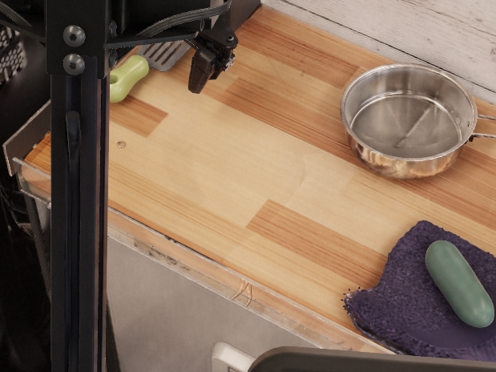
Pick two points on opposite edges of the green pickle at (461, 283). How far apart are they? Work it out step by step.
Physical span: about 2.4 cm
Opposite edges: (443, 295), (475, 274)
Span in pixels = sqrt((475 - 443)^2 + (295 - 274)^2) = 38 px
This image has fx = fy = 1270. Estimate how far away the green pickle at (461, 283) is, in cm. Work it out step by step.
Distance from the camera = focal length * physical span / span in pixels = 1270 * 2.4 / 38 = 80.2 cm
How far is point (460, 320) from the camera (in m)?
0.83
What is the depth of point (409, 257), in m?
0.86
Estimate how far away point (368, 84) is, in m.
0.95
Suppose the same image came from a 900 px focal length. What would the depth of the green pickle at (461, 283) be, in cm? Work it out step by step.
Distance from the camera = focal length * physical span / span in pixels = 900 * 2.4 / 38 = 56.8 cm
